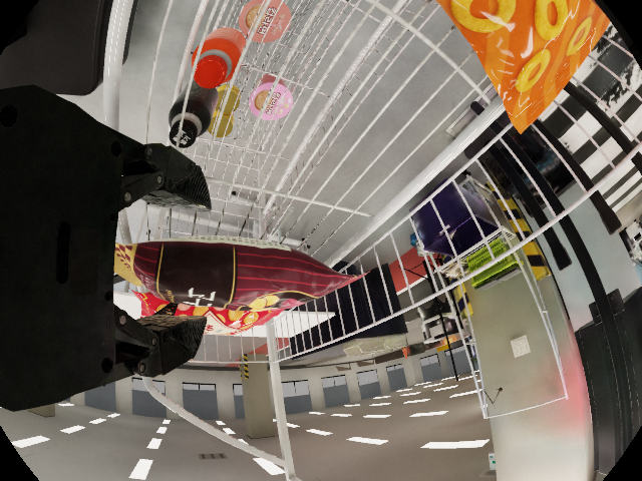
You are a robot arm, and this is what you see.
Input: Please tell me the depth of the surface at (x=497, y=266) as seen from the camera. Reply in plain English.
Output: It's 1240 millimetres away.
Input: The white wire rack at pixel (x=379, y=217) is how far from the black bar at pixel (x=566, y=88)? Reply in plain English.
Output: I get 1447 millimetres.
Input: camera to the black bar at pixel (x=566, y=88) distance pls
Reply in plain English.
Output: Somewhere near 681 millimetres.
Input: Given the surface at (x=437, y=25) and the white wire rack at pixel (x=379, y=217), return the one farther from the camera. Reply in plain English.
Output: The surface at (x=437, y=25) is the more distant one.
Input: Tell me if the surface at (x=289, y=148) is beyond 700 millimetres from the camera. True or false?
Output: True
